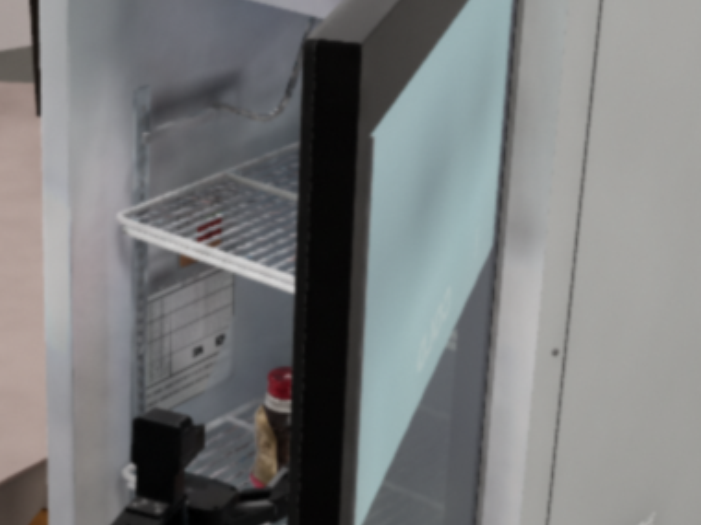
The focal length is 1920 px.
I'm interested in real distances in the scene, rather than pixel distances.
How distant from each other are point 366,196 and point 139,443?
75.3 centimetres

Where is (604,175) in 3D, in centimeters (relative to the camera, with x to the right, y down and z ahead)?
(20.1, -6.9, 152.0)

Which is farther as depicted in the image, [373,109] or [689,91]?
[689,91]

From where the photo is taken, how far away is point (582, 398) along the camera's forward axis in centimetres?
160.1

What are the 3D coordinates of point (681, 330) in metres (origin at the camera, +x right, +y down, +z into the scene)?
(0.300, 0.062, 1.732)

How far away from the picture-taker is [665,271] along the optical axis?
1.666 m

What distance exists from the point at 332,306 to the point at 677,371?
2.914ft

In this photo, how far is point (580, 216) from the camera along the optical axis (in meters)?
1.496

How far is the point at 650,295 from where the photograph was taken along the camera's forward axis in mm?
1655

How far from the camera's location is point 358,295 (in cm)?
93.9

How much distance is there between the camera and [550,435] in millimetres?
1572

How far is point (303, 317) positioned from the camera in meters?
0.929

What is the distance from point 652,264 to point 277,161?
50.8 cm

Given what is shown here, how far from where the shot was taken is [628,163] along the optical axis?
1.549 metres

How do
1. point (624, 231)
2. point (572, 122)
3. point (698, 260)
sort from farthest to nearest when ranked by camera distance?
1. point (698, 260)
2. point (624, 231)
3. point (572, 122)

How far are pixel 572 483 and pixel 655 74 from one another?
1.169ft
